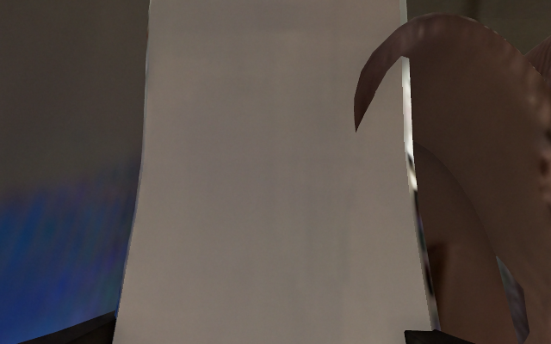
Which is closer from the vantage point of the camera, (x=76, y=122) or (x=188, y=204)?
(x=188, y=204)

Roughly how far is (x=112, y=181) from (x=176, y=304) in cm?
7.7

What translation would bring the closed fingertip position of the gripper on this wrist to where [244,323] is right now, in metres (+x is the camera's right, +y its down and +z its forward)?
(-0.001, -0.012, -0.029)

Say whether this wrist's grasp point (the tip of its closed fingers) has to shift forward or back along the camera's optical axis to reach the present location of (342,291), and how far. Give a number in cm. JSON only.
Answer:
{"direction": "back", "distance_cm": 2.9}

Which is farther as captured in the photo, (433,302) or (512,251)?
(512,251)

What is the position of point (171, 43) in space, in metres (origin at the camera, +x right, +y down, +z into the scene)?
(-0.031, -0.039, 0.102)

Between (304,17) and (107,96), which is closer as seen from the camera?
(304,17)

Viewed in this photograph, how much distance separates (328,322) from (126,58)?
124mm

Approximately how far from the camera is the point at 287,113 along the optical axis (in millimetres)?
87

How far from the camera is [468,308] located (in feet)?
0.379

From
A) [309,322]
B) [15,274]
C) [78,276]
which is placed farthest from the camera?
[78,276]

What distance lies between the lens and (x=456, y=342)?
0.190 feet

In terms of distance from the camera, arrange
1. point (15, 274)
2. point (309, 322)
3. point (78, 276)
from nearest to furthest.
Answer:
point (309, 322), point (15, 274), point (78, 276)

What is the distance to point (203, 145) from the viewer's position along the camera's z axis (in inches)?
3.40

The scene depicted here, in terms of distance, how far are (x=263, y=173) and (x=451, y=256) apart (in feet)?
0.272

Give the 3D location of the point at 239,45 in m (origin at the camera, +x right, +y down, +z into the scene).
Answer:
(-0.010, -0.037, 0.098)

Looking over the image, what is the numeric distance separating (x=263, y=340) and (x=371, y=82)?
64mm

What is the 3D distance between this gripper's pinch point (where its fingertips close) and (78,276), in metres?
0.065

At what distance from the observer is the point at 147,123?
9.1 centimetres

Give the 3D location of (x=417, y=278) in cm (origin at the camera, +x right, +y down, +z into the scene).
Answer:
(2.9, 2.2, 6.8)

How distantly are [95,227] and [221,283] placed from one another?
0.242 ft

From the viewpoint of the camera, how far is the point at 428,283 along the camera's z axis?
0.070 metres

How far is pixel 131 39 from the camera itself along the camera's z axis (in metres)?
0.138

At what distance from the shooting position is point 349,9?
0.323 feet

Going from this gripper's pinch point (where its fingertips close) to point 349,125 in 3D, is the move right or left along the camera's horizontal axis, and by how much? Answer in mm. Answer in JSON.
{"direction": "right", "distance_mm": 24}

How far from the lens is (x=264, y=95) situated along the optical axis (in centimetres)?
9.0
